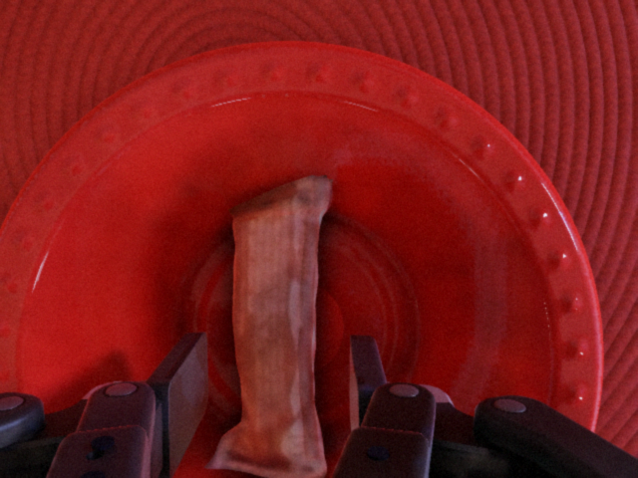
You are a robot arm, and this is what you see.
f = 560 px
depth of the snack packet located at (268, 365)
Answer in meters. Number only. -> 0.163
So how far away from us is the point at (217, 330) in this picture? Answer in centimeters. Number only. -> 17.6
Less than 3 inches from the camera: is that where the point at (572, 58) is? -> No.
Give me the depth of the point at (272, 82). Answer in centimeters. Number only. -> 12.8
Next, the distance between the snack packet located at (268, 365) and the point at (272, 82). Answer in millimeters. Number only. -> 81
